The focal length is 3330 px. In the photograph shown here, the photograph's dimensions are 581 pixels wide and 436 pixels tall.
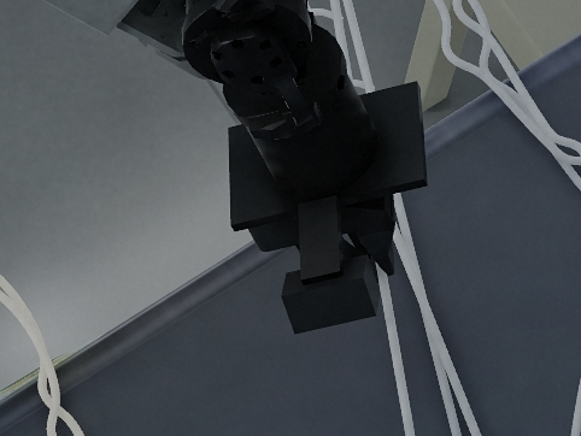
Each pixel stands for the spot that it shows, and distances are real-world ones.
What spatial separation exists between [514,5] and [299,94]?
3.270 ft

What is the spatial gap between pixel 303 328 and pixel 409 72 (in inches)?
52.89

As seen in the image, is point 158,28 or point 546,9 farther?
point 546,9

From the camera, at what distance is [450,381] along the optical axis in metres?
1.802

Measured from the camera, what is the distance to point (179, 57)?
1615mm

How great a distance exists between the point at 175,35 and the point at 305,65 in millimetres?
72

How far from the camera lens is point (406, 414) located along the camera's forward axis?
173.2cm

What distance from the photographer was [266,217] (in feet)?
5.496

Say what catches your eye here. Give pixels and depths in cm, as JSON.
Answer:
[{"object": "white hanger", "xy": [580, 399], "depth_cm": 173.1}]

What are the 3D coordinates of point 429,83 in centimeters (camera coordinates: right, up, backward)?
(12.2, 11.8, -292.0)

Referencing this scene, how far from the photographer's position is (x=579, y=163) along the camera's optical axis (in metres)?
1.832

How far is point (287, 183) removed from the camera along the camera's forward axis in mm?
1670

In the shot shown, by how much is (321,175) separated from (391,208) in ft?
0.162

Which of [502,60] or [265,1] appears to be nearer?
[265,1]

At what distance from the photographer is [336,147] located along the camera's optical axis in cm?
164.8

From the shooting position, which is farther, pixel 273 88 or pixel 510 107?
pixel 510 107

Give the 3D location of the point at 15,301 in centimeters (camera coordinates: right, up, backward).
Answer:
(-15.1, -4.6, -182.1)

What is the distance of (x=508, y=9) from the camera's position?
2.567 meters
